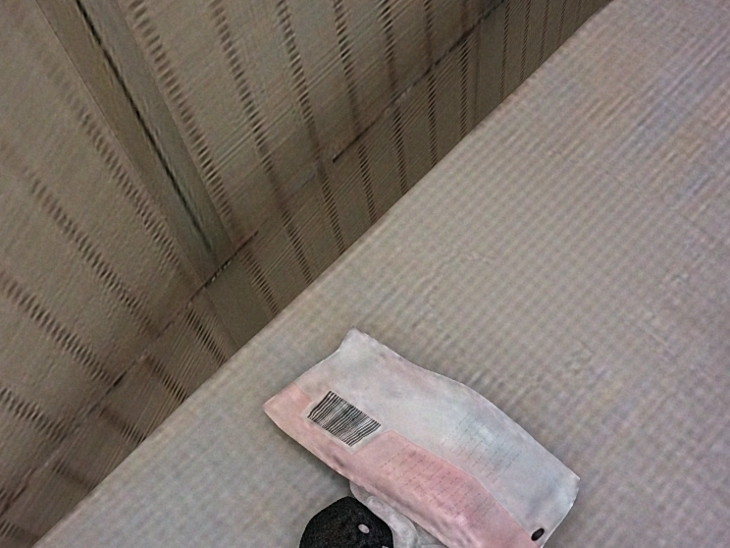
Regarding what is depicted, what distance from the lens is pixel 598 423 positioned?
644 mm

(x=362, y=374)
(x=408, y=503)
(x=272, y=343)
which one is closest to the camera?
(x=408, y=503)

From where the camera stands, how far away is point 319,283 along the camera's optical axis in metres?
0.713

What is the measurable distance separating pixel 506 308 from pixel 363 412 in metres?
0.150

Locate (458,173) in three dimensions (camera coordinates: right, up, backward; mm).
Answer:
(79, 84, -745)

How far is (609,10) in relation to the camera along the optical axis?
0.804 meters

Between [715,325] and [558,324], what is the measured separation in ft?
0.381

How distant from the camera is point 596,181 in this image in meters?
0.730

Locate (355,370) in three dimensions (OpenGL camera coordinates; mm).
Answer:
(-7, -70, -639)

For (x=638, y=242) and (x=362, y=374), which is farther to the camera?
(x=638, y=242)

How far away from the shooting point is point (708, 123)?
29.29 inches

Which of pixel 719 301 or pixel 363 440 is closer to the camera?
pixel 363 440

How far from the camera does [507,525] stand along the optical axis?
0.572 meters

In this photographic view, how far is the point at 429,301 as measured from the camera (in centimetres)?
69.7

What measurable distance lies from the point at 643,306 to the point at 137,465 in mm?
400

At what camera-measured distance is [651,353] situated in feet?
2.176

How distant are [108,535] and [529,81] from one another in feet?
1.658

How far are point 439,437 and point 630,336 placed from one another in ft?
0.586

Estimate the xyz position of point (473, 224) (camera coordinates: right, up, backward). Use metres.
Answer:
(0.088, 0.040, -0.723)

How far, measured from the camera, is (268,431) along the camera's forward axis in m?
0.664

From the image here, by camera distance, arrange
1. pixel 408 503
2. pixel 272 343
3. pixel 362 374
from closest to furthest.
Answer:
pixel 408 503
pixel 362 374
pixel 272 343

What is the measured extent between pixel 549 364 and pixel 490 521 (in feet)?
0.473
